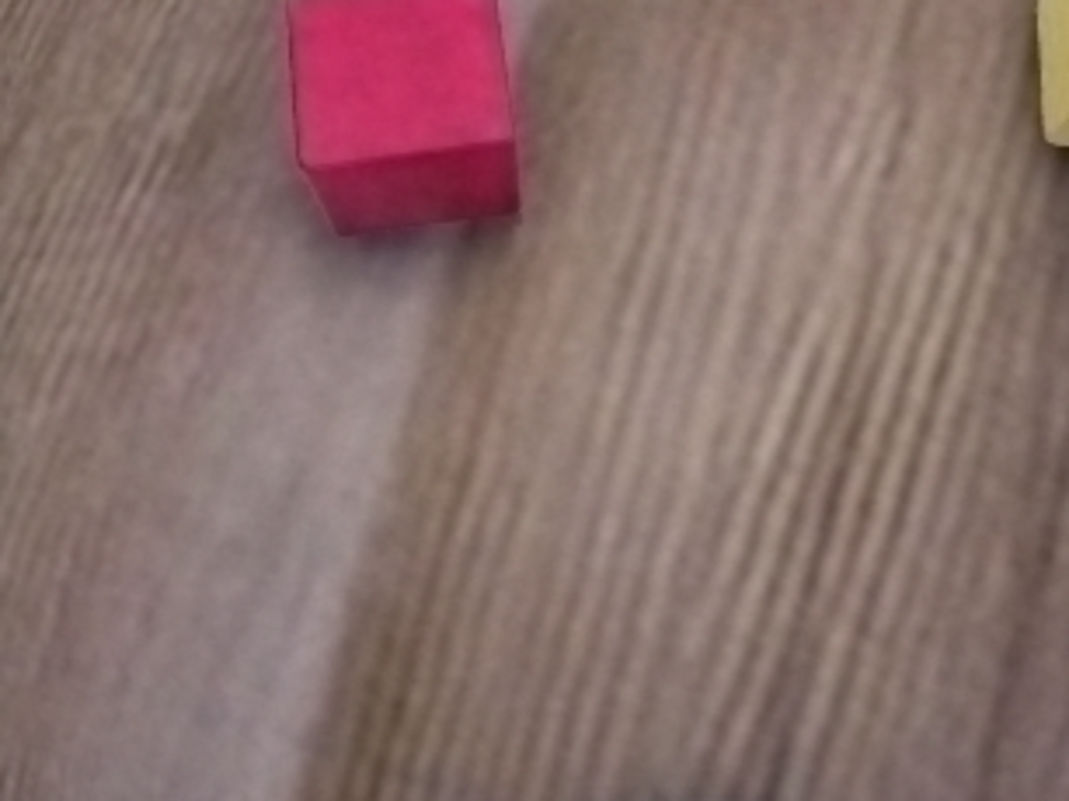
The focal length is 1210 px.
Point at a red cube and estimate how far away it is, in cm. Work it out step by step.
Location: (409, 50)
Opposite edges: (293, 118), (509, 87)
Apparent size = √((509 - 293)² + (118 - 87)²) = 218 px
Physical size ≈ 3.0 cm
Depth = focal length × physical size / apparent size = 1210 × 3.0 / 218 = 16.7 cm
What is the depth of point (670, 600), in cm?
17.9
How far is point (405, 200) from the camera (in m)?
0.172
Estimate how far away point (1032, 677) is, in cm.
17.8
